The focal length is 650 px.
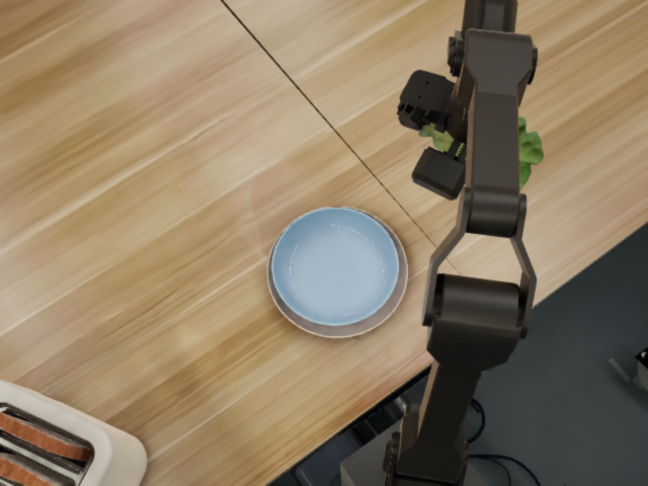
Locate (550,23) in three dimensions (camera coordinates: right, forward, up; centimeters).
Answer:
(42.1, 121.6, 40.8)

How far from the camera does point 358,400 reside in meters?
0.952

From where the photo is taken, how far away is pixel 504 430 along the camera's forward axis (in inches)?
65.00

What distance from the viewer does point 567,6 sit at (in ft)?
4.039

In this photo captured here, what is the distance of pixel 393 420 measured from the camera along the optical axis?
5.252 ft

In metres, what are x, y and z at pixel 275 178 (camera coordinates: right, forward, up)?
(-0.081, 1.102, 0.108)

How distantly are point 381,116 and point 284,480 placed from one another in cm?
95.9

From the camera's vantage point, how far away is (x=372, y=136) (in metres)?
1.130

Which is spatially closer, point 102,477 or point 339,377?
point 102,477

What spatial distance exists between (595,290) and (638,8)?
81.8 cm

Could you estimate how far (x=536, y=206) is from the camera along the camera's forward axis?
1.068 metres

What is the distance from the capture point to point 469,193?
515 mm

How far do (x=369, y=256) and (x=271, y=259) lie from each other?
0.153m

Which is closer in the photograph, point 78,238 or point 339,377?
point 339,377

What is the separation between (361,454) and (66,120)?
2.527 feet

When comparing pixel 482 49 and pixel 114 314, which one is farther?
pixel 114 314

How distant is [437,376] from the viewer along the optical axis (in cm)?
58.9
